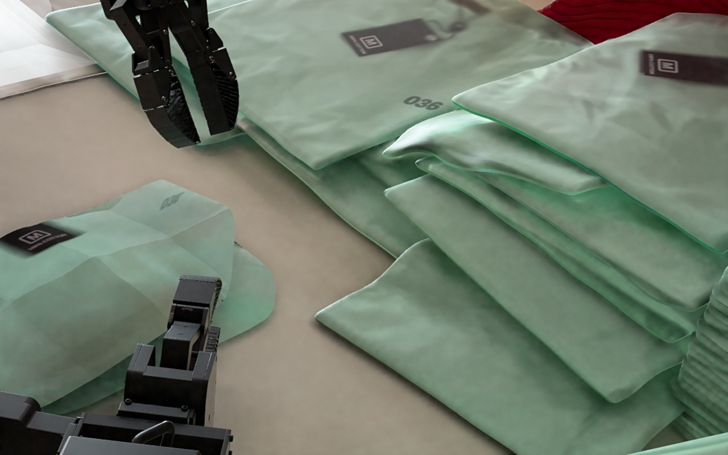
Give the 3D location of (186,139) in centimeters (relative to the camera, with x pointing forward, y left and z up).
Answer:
(118.8, 15.0, 7.5)

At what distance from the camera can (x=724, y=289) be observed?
106.2cm

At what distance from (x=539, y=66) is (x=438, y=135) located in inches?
8.95

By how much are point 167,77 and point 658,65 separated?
0.47 meters

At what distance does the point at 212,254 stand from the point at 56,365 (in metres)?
0.19

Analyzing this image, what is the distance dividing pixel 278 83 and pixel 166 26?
0.22m

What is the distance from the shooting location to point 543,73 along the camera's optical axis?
1.31m

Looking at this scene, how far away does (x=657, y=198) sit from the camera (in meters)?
1.14

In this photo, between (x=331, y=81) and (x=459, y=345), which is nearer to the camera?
(x=459, y=345)

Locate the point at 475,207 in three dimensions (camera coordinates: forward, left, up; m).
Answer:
(1.223, -0.097, 0.017)

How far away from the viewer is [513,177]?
1.21 m

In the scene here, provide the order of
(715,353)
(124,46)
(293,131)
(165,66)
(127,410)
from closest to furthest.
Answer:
(127,410) < (715,353) < (165,66) < (293,131) < (124,46)

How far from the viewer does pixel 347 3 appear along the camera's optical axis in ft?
4.97

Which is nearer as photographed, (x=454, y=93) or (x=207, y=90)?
(x=207, y=90)

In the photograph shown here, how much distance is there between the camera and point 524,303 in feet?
3.77

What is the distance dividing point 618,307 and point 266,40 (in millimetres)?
500

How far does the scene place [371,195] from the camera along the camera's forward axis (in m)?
1.31

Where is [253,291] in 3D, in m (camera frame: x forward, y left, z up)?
(1.173, 0.092, -0.053)

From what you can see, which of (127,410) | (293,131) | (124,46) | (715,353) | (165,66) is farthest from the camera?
(124,46)

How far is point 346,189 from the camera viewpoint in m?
1.31

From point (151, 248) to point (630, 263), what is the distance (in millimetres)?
388

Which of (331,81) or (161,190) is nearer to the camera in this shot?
(161,190)

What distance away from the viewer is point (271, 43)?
1440mm
